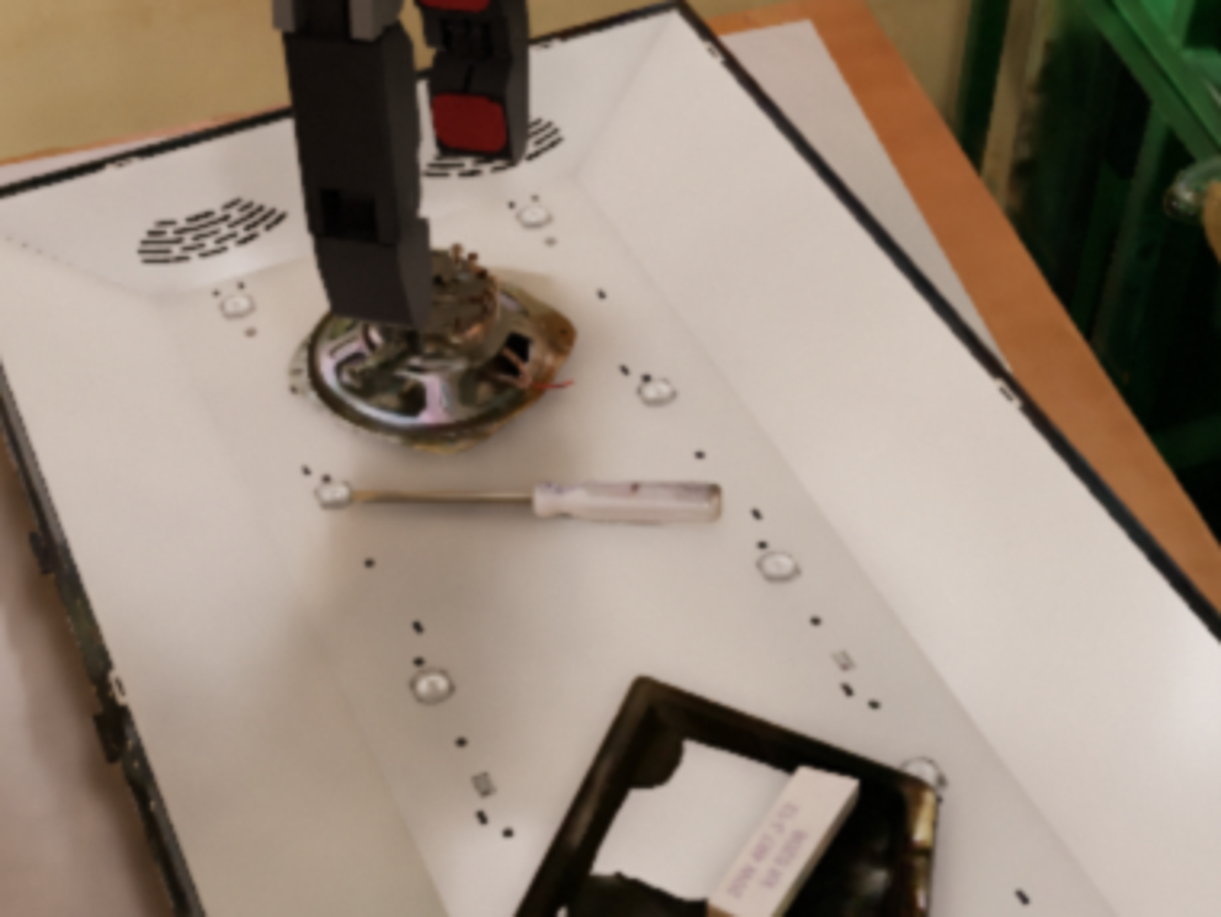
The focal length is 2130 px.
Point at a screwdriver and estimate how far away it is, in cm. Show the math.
Position in the image: (648, 498)
Edge pixels: (366, 501), (720, 501)
Size in the image = 720 − 366 = 354 px
True size ≈ 15.6 cm
Distance from the camera = focal length × true size ÷ size in the image = 2130 × 15.6 ÷ 354 = 93.9 cm
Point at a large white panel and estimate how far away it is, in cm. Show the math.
Position in the image: (203, 524)
Edge pixels: (202, 907), (1137, 548)
Size in the image = √((1137 − 202)² + (907 − 548)²) = 1002 px
True size ≈ 39.7 cm
Distance from the camera = focal length × true size ÷ size in the image = 2130 × 39.7 ÷ 1002 = 84.4 cm
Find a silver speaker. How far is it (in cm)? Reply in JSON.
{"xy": [376, 389], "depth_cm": 98.8}
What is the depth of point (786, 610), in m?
0.887
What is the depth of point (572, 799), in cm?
82.7
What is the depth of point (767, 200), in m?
1.035
